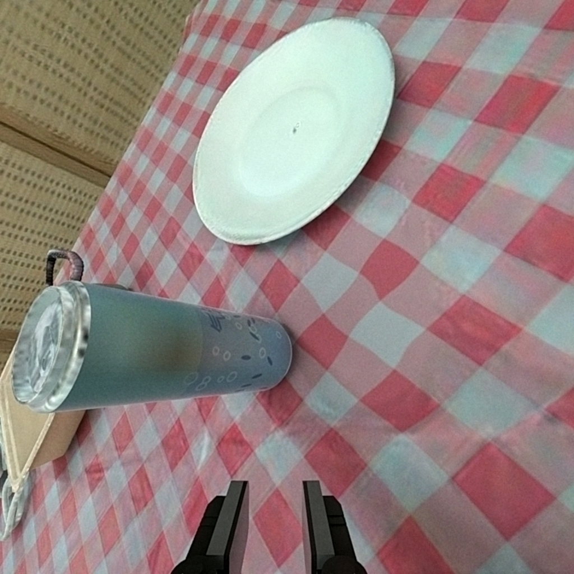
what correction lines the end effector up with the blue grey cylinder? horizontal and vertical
Left by 4.7 centimeters / up by 5.5 centimeters
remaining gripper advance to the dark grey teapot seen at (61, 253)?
20.2 centimeters
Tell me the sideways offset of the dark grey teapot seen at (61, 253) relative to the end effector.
Left by 23.1 centimeters
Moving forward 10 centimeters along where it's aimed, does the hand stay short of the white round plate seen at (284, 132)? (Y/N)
Y
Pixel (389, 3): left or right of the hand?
Right
